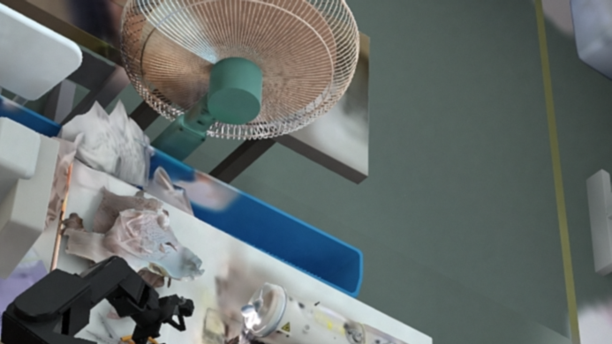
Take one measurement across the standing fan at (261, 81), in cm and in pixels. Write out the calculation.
Actual size: about 54.7 cm
Edge pixels: (130, 81), (350, 81)
Size in pixels = 350 - 130 = 220 px
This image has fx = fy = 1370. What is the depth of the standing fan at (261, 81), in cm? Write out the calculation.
Depth = focal length * actual size / size in pixels = 1370 * 54.7 / 220 = 340.6 cm
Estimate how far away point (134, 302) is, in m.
2.682
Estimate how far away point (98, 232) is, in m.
2.985
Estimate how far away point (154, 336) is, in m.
2.709
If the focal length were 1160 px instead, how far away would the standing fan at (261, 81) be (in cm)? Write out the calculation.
Depth = focal length * actual size / size in pixels = 1160 * 54.7 / 220 = 288.4 cm
